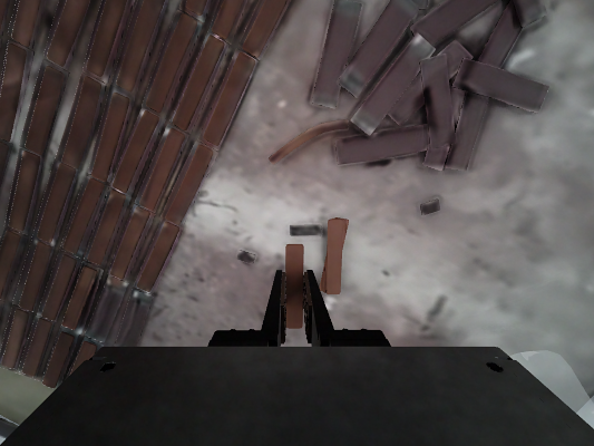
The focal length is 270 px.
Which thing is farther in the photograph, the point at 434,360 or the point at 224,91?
the point at 224,91

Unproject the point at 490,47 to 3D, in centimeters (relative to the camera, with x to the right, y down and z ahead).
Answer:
(13.0, -11.8, 18.9)

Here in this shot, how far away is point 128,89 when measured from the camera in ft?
0.62

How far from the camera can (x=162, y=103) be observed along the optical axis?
0.629 ft

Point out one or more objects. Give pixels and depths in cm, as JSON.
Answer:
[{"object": "dark rectangular strip", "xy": [341, 12], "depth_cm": 18.2}]

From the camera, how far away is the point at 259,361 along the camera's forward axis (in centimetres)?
9.3

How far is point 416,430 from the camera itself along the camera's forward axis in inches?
2.78

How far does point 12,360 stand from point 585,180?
509 mm

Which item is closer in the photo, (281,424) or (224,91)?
(281,424)

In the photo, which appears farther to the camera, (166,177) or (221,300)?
(221,300)

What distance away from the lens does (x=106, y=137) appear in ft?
0.64

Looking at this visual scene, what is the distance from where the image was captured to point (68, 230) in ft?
0.70

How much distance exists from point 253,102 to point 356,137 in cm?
7.9

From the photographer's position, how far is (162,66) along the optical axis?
186 mm

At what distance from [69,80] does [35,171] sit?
0.07 metres

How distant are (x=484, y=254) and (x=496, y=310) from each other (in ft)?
0.18

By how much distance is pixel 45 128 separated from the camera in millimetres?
193

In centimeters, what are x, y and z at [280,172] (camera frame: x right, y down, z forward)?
(-1.3, -3.9, 20.9)
